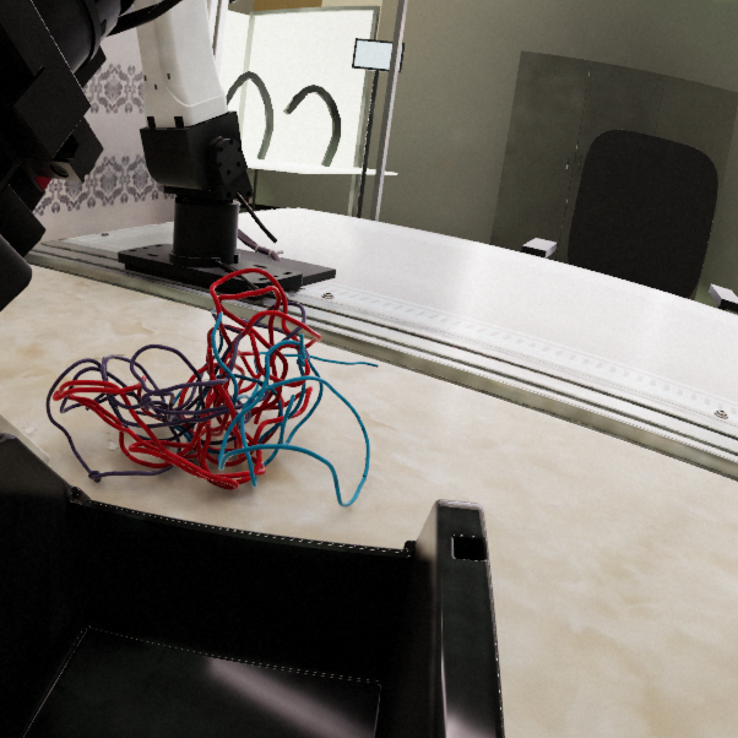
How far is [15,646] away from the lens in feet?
0.43

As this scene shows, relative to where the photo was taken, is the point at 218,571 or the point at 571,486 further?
the point at 571,486

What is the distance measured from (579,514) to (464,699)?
21.3 cm

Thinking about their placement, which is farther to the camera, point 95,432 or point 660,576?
point 95,432

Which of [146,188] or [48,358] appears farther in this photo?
[146,188]

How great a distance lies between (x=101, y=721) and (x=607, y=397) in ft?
1.25

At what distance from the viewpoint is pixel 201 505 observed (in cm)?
24.7

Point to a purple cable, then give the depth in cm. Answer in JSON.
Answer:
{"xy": [185, 412], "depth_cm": 25.4}

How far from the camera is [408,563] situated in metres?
0.16

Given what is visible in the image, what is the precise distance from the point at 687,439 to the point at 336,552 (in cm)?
30.4

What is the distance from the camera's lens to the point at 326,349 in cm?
43.8

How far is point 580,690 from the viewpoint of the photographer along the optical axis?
17.1 cm

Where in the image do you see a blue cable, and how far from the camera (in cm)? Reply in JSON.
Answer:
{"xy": [330, 466], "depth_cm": 22.8}

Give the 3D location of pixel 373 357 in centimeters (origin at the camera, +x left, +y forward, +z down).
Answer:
(-0.3, 48.0, -0.9)

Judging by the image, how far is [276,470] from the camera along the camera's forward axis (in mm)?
280

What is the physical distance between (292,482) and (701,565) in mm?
189

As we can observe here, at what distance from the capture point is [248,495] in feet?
0.84

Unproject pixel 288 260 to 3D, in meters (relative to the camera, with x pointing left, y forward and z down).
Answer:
(0.085, 0.656, -0.116)

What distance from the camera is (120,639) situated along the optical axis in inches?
6.65
